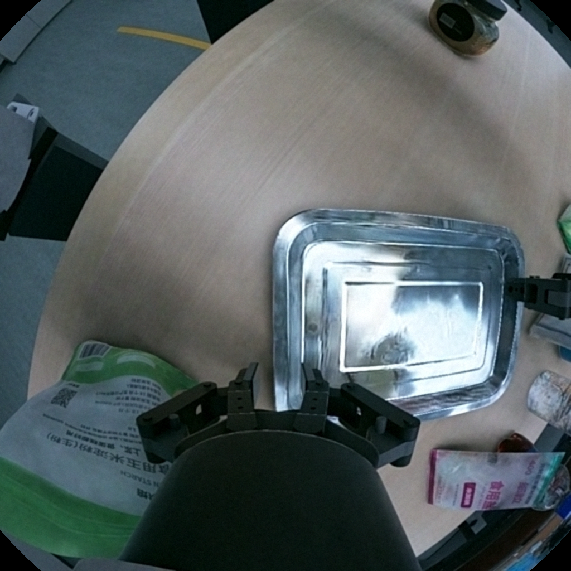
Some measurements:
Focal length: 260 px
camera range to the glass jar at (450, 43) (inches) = 7.0
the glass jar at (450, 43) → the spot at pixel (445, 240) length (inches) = 11.1
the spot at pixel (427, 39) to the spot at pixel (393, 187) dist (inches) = 9.6
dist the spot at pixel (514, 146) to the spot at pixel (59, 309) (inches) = 22.2
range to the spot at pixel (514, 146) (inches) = 7.7
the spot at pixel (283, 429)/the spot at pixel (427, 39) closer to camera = spot at pixel (283, 429)
